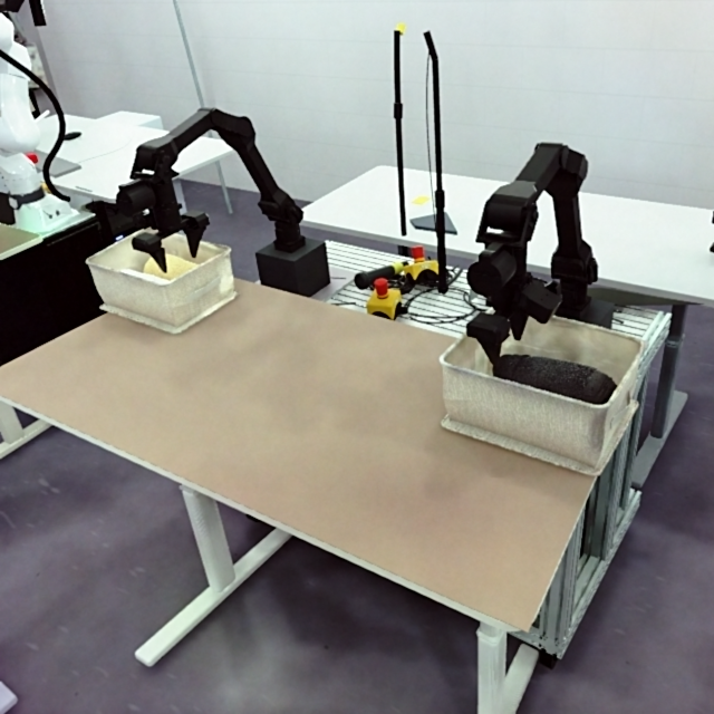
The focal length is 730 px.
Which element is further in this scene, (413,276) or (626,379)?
(413,276)

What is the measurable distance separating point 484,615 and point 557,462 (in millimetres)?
317

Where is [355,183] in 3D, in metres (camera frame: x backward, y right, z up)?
(-2.852, -0.007, 0.681)

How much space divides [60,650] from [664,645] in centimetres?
163.1

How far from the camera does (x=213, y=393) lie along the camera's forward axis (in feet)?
4.716

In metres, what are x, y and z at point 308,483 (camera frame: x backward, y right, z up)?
(-1.193, -0.080, -0.208)

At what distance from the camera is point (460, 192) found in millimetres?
2671

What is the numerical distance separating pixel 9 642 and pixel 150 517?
55.0 centimetres

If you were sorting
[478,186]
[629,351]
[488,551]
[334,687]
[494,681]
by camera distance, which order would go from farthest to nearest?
[478,186] > [334,687] > [494,681] > [629,351] > [488,551]

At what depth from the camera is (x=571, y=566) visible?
160.2 centimetres

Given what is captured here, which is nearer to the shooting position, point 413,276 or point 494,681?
point 494,681

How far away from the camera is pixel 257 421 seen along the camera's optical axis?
134.8 cm

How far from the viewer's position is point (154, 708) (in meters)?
1.855

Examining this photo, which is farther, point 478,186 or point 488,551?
point 478,186

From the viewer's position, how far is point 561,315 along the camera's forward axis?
1.573 metres

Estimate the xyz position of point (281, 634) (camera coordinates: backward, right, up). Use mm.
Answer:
(-2010, -208, -767)

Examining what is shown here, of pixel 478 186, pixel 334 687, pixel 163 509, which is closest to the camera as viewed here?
pixel 334 687

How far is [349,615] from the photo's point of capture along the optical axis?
2.043 metres

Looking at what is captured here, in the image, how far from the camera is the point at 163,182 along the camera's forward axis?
1570mm

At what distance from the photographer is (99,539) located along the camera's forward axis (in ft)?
7.802

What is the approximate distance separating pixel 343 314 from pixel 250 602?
0.968 meters

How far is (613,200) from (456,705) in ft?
5.511

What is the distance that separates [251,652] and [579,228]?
1.390 m
